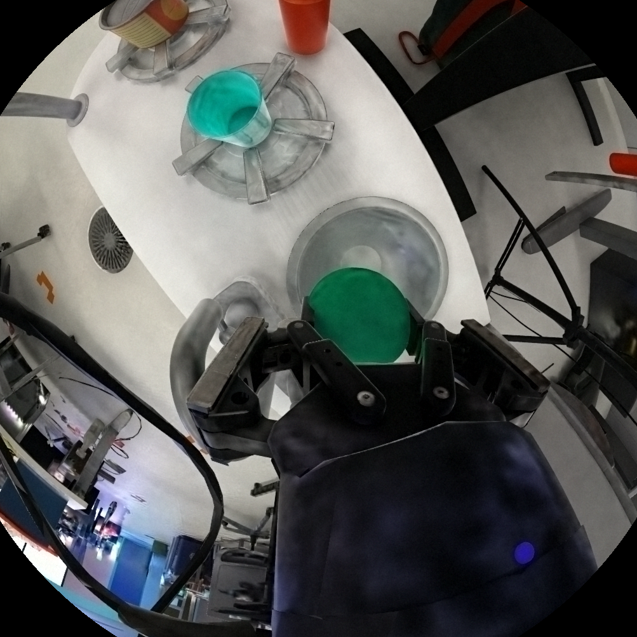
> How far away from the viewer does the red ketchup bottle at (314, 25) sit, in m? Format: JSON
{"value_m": 0.100}
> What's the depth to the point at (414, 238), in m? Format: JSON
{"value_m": 0.253}
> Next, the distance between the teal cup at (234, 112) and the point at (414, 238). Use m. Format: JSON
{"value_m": 0.213}
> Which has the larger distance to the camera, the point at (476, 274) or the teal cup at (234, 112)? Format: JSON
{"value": "point at (476, 274)"}
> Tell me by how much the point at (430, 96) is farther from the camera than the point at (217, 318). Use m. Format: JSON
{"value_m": 0.184}
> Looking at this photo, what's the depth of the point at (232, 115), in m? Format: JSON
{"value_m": 0.162}
